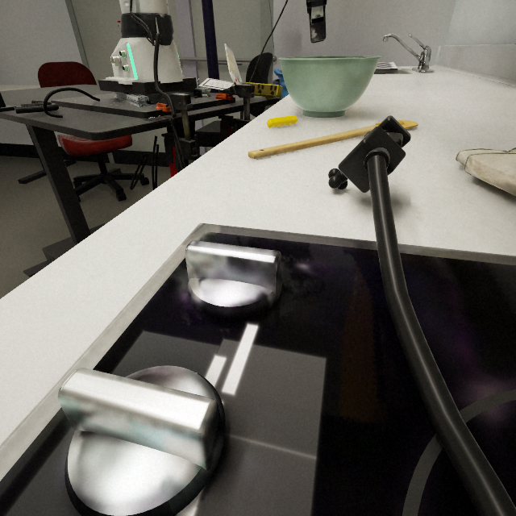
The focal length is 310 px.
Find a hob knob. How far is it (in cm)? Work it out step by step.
Position in the image: (218, 293)
Endpoints: (187, 277), (281, 288)
Apparent span = sqrt((281 - 187)^2 + (288 - 277)^2) = 95 px
Real span: about 4.3 cm
Depth = focal length * real span / apparent span = 310 * 4.3 / 95 = 14.0 cm
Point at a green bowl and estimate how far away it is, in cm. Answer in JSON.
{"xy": [340, 82], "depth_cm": 48.1}
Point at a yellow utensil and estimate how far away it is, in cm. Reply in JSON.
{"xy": [341, 136], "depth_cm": 40.1}
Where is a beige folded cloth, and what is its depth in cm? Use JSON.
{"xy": [487, 166], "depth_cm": 25.2}
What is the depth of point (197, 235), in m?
0.19
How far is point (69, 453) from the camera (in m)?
0.08
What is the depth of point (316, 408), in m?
0.10
